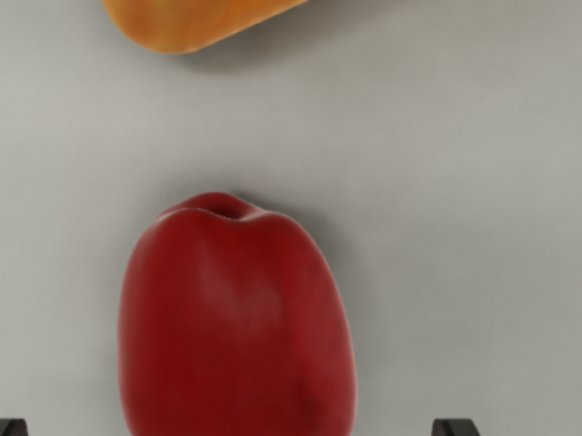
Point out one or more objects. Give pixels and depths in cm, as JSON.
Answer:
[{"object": "red bell pepper", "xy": [240, 315], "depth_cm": 13.8}]

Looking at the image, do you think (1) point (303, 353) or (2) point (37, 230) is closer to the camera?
(1) point (303, 353)

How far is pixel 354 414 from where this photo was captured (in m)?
0.158

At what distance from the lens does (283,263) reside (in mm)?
141

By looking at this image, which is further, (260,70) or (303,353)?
(260,70)

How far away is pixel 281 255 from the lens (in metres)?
0.142

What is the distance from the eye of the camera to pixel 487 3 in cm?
17.5

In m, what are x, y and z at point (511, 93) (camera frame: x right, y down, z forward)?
(0.061, -0.035, 0.184)

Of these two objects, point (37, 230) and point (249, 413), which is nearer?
point (249, 413)

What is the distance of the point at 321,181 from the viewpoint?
18.8 centimetres

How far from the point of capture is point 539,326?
210 mm

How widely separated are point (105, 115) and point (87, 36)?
0.022 metres

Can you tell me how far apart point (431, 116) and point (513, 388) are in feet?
0.315

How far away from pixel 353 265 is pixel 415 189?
0.030 metres

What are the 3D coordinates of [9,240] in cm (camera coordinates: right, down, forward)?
(-8.4, 0.7, 18.7)

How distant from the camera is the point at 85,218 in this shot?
186 millimetres

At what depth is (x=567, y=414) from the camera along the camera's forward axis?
0.729ft
